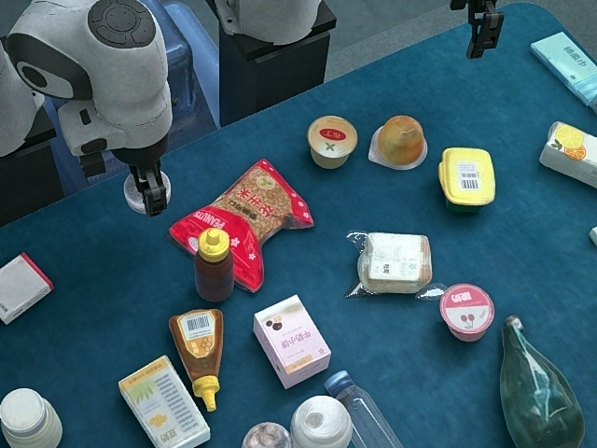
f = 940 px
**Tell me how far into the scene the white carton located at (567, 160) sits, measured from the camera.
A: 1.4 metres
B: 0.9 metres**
A

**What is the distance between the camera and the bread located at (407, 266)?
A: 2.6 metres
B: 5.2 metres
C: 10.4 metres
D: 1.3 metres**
D

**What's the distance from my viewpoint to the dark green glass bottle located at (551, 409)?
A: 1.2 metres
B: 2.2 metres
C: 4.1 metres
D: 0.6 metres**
A

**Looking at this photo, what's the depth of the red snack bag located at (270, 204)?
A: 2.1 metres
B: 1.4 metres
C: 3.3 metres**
B

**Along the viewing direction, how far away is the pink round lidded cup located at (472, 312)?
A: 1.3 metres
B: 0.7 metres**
A

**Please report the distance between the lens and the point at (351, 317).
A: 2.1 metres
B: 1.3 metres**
B

